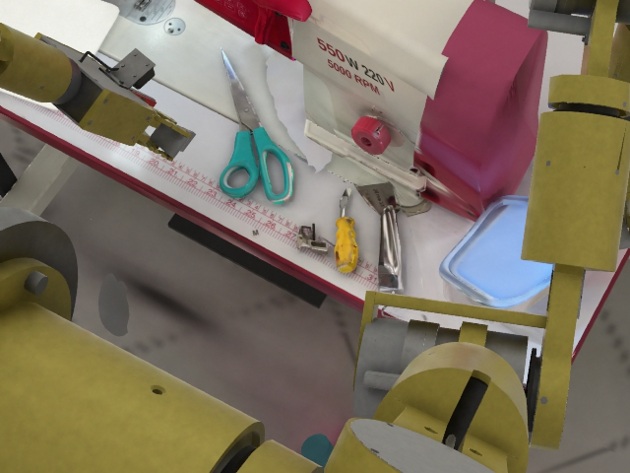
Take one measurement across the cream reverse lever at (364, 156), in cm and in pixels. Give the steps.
Real size ≈ 14.5 cm
Edges: (304, 128), (426, 186)
Size in pixels = √((426 − 304)² + (186 − 128)²) = 135 px
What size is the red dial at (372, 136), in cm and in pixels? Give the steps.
Real size ≈ 4.0 cm
Edges: (355, 123), (386, 147)
Size in pixels = √((386 − 355)² + (147 − 123)²) = 39 px
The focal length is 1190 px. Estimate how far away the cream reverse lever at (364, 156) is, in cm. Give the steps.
Depth = focal length × real size / size in pixels = 1190 × 14.5 / 135 = 127.8 cm
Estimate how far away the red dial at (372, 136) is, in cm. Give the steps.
Depth = focal length × real size / size in pixels = 1190 × 4.0 / 39 = 122.1 cm
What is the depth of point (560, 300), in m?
0.804
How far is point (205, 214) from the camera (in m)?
1.293
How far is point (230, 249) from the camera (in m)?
1.988
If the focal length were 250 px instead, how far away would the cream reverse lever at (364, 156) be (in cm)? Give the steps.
Depth = focal length × real size / size in pixels = 250 × 14.5 / 135 = 26.9 cm
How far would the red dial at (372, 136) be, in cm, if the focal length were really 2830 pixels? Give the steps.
Depth = focal length × real size / size in pixels = 2830 × 4.0 / 39 = 290.3 cm
